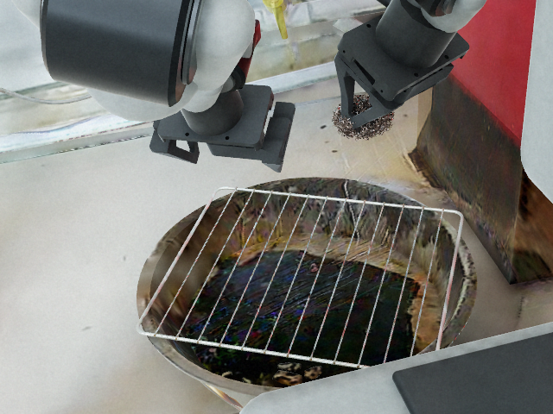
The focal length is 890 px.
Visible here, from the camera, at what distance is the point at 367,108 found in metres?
0.78

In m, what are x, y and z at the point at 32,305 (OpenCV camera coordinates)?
(-0.316, 0.128, 1.151)

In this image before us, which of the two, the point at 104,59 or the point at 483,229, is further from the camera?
the point at 483,229

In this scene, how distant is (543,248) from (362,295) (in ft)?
0.80

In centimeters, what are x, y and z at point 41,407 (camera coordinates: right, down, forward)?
(-26.7, 22.7, 100.6)

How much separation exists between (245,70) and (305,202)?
379 mm

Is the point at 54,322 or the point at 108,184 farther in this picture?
the point at 108,184

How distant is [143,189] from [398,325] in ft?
1.71

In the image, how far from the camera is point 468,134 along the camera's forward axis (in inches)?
46.06

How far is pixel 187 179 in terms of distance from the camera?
53.91 inches

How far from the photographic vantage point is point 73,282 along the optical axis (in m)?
1.19

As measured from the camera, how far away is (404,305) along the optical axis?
1021mm

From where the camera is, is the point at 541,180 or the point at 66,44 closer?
the point at 66,44

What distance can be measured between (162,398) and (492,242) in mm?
467

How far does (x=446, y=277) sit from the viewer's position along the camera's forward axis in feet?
3.35

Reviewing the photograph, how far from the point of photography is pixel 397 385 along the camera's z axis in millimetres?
721

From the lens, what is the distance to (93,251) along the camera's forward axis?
1.24 m

